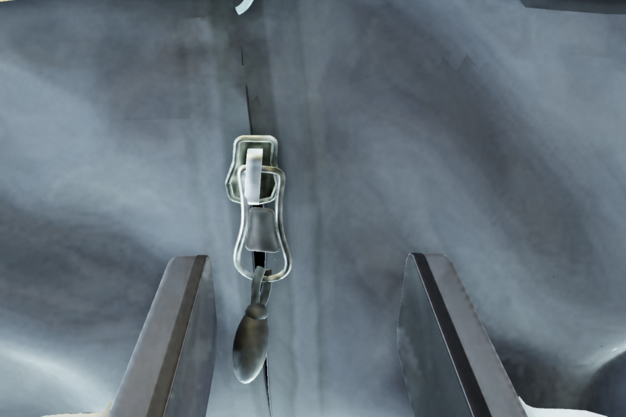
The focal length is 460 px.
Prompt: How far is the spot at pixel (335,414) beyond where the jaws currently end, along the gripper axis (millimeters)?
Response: Around 15 mm.

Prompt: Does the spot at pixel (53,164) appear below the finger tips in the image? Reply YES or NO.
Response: NO.

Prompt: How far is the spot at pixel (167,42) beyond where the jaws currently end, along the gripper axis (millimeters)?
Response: Around 21 mm.

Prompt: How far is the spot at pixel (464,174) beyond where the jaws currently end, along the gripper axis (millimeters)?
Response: Around 24 mm.

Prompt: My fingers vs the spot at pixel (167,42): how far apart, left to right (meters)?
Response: Left 0.024 m.

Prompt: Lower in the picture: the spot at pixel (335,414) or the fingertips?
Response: The spot at pixel (335,414).

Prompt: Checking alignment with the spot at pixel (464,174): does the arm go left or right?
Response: Right.

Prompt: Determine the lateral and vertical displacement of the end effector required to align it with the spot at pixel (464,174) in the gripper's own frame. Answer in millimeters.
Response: Right 32 mm, up 12 mm.

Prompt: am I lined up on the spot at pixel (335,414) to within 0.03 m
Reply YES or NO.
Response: NO.

